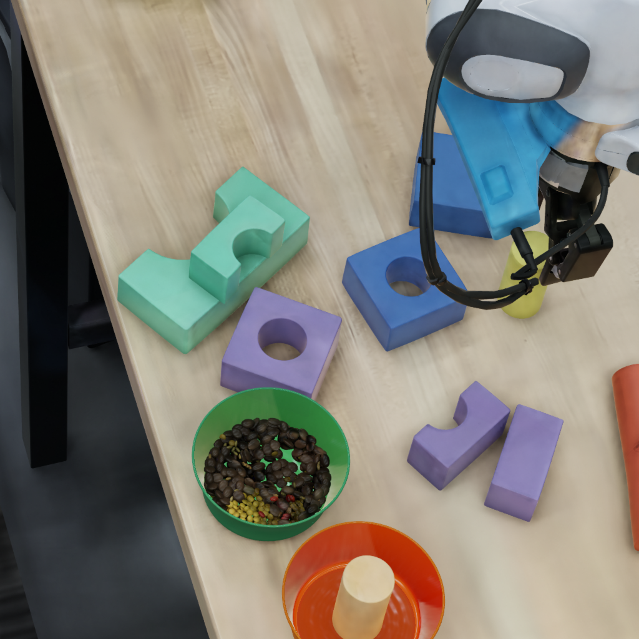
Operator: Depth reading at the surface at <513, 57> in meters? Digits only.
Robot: 1.48
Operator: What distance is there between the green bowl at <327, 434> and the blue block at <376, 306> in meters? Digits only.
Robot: 0.12
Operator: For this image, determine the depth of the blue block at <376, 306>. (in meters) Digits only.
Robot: 1.77
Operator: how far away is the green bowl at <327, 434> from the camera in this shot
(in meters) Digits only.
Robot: 1.70
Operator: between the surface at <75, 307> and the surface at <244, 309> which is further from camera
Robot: surface at <75, 307>
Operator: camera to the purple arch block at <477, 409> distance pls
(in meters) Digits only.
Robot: 1.73
